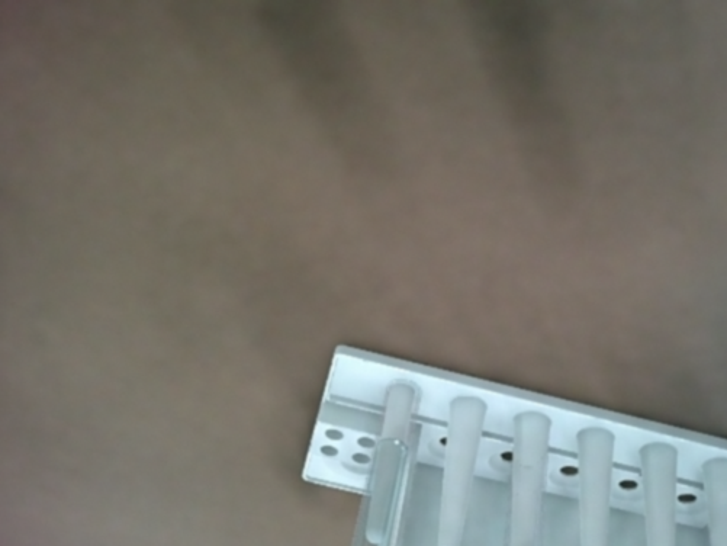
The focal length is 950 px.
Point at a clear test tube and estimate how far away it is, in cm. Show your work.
Location: (382, 507)
Edges: (365, 477), (403, 486)
Apparent span = √((403 − 365)² + (486 − 477)²) = 39 px
Actual span ≈ 1.4 cm
Distance = focal length × actual span / apparent span = 950 × 1.4 / 39 = 34.1 cm
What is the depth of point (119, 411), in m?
0.44
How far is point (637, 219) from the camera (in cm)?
31.7
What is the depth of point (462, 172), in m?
0.31
